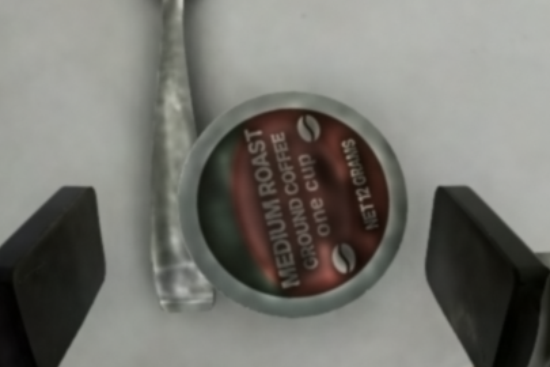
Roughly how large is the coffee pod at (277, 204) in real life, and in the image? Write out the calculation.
Actual span ≈ 4.9 cm
Edge pixels: (177, 204), (408, 204)
Span in pixels = 408 - 177 = 231 px
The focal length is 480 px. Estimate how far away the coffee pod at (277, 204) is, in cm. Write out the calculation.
Depth = focal length × actual span / span in pixels = 480 × 4.9 / 231 = 10.2 cm
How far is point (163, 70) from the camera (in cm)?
14.8
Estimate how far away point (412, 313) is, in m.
0.14
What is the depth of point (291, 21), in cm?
16.4
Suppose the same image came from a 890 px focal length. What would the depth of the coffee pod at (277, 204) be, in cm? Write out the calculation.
Depth = focal length × actual span / span in pixels = 890 × 4.9 / 231 = 18.9 cm
